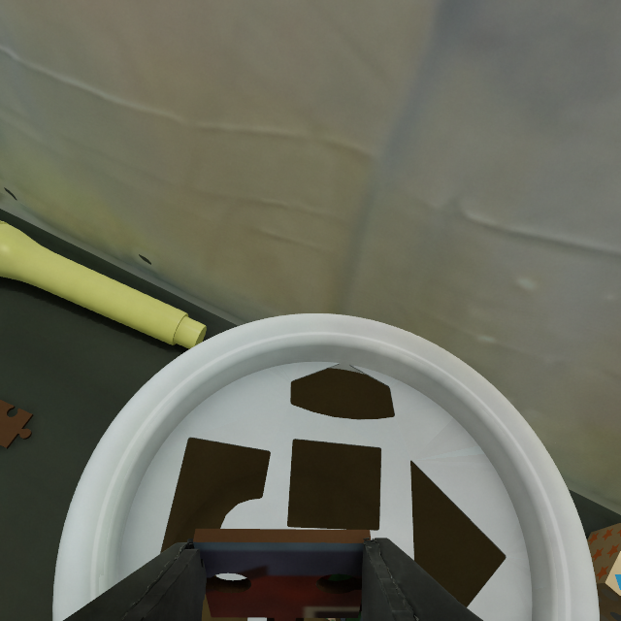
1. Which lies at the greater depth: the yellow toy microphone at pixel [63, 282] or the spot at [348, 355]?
yellow toy microphone at pixel [63, 282]
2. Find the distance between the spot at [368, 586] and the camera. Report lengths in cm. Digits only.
7.8
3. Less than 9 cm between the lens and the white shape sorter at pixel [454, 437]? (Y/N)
N
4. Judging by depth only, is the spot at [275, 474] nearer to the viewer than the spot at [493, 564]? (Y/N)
Y
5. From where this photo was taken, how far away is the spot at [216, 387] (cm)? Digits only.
20.3
